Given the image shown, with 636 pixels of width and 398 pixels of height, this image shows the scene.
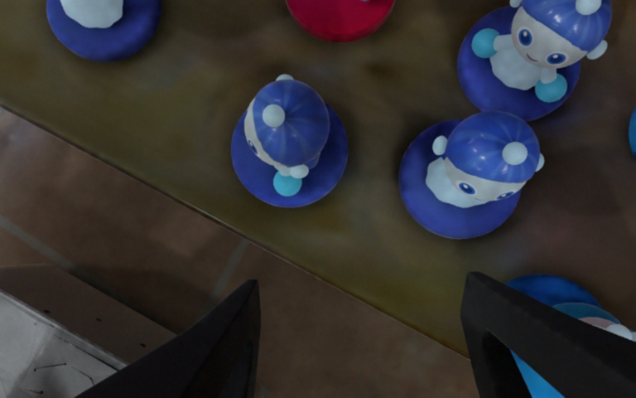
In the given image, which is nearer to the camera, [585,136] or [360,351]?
[585,136]

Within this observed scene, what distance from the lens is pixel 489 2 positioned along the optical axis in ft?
0.581

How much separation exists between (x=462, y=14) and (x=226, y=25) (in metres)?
0.095

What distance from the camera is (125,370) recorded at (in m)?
0.063

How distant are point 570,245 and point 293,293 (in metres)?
0.695

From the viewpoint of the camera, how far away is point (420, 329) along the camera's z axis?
16.6cm

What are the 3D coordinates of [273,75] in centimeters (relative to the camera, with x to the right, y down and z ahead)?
(-1.8, -5.0, 17.8)

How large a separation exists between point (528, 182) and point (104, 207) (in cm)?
84.7

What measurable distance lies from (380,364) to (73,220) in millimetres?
646

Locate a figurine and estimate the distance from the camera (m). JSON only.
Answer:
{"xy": [462, 185], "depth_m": 0.131}

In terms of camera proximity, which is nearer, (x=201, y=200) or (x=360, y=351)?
(x=201, y=200)

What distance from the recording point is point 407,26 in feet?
0.582

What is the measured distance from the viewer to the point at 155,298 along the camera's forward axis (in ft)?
2.748

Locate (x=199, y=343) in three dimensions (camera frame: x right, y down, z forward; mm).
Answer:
(-19, 24, 72)

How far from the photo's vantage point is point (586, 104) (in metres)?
0.171

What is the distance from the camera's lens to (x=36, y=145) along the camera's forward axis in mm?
873

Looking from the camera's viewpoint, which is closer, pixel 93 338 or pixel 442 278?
pixel 442 278

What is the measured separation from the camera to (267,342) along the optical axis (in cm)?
82.2
